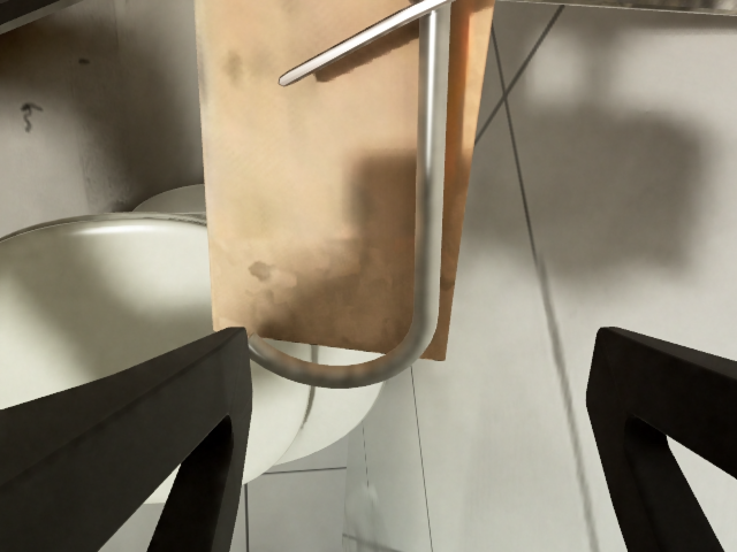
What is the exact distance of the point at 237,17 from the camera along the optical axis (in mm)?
143

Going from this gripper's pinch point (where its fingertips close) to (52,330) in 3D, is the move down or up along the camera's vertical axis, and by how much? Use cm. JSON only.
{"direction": "down", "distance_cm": 4.7}

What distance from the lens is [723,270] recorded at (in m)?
0.299

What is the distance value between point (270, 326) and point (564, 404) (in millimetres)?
327

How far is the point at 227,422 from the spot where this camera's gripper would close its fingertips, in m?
0.031

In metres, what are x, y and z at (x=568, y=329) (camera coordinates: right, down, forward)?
(0.138, 0.037, 0.443)

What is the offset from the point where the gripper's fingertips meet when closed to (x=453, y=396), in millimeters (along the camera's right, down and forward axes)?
(83, 116, 588)

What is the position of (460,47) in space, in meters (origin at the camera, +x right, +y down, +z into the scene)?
(0.022, -0.055, 0.154)

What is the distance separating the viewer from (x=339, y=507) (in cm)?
146.7

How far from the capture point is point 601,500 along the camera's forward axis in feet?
1.336

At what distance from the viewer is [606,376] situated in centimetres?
9.3

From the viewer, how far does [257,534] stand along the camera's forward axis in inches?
57.51

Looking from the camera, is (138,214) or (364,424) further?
(364,424)

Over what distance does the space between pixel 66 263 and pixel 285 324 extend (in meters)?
0.576

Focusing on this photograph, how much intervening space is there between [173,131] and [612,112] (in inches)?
32.19

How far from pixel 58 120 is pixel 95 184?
113 mm

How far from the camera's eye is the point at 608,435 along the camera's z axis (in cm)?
9.2

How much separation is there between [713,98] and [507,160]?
0.776 feet

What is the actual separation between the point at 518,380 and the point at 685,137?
257mm

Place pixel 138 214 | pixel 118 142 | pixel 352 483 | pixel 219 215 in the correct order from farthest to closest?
pixel 352 483 > pixel 118 142 > pixel 138 214 > pixel 219 215

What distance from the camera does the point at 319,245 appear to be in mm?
170

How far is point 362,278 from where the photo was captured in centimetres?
17.7

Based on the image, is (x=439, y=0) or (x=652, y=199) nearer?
(x=439, y=0)

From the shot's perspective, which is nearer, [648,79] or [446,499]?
[648,79]

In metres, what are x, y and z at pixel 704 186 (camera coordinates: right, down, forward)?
(0.163, -0.043, 0.310)

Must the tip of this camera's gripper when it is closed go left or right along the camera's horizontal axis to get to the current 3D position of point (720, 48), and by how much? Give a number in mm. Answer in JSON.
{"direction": "right", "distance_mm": 156}

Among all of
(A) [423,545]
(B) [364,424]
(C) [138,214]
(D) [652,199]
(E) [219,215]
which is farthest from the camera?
(B) [364,424]
